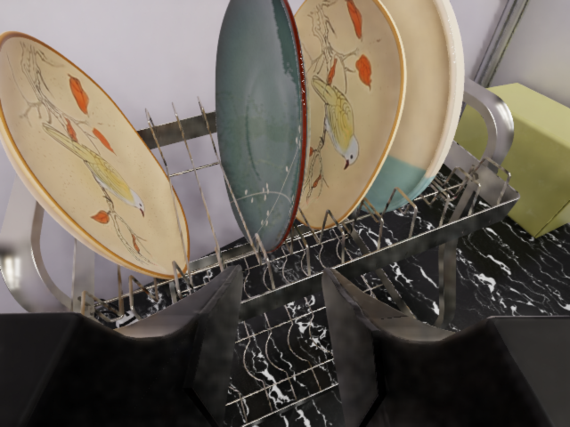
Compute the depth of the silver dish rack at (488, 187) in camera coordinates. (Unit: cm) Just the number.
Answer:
29.4
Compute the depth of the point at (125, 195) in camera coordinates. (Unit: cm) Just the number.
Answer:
27.2
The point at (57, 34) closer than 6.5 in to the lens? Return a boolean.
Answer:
False
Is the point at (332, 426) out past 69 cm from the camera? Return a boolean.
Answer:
False
